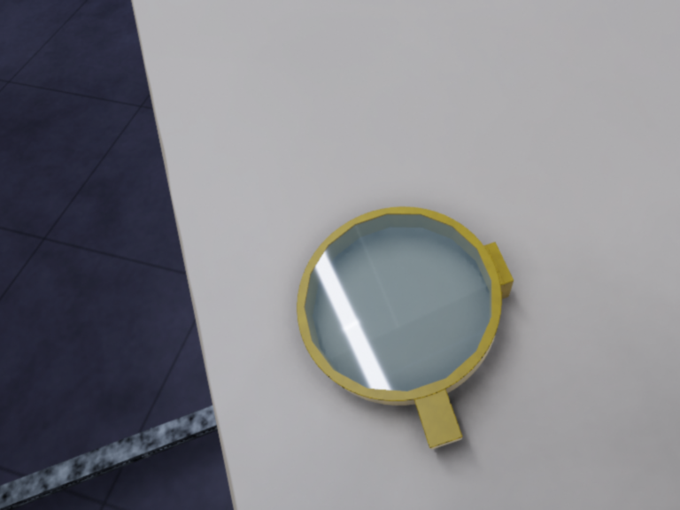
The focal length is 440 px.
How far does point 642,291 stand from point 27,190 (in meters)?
1.553

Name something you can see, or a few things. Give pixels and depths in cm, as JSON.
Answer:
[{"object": "glass", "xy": [383, 272], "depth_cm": 21.0}]

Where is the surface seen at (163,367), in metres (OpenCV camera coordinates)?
(-0.396, 0.256, 1.042)

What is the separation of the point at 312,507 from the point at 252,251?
0.424 feet

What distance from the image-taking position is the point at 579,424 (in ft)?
0.603

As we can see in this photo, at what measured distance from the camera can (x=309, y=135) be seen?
28.3cm

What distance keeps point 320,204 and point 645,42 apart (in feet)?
0.851

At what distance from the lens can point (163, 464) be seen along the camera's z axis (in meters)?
0.943

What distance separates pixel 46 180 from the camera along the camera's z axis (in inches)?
53.53

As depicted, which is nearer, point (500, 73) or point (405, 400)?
point (405, 400)

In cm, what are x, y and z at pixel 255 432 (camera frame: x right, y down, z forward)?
(-3.7, 8.0, 20.2)

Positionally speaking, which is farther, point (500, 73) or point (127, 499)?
point (127, 499)

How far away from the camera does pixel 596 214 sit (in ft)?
0.758

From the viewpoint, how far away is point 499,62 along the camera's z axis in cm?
29.6

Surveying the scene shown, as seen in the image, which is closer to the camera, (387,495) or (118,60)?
(387,495)

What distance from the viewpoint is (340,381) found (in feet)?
0.628

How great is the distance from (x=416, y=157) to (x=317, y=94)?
0.086m

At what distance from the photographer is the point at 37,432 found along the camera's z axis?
1.010 metres
